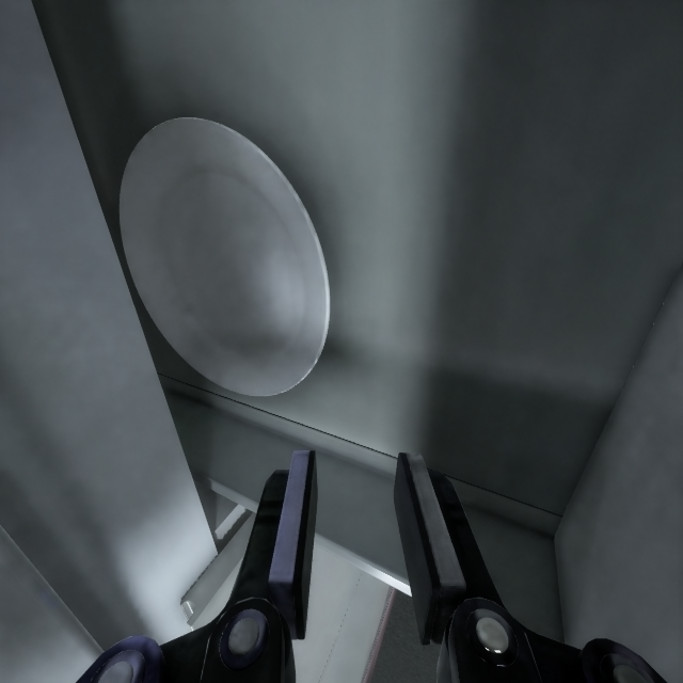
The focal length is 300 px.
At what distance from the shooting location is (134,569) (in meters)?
0.170

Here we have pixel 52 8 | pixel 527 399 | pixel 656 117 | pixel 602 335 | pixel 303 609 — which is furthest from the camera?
pixel 52 8

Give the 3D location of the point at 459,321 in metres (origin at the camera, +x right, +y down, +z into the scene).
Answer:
(0.065, -0.011, 0.167)

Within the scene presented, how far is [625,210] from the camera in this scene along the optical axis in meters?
0.120

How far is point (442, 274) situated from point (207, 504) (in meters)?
0.256

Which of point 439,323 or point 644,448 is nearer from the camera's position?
point 644,448

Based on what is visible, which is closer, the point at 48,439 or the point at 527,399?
the point at 48,439

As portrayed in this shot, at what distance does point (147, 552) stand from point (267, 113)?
258 millimetres

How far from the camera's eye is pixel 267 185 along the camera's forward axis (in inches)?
6.73

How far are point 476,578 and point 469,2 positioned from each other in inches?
7.36

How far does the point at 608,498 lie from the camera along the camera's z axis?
139 millimetres

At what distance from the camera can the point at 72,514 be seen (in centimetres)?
13.7

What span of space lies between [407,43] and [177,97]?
146 mm

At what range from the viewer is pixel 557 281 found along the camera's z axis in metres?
0.139

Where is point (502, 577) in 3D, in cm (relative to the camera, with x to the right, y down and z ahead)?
(9.3, 13.6, 17.6)

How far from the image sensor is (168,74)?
18.6 centimetres

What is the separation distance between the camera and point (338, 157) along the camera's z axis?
0.161 metres
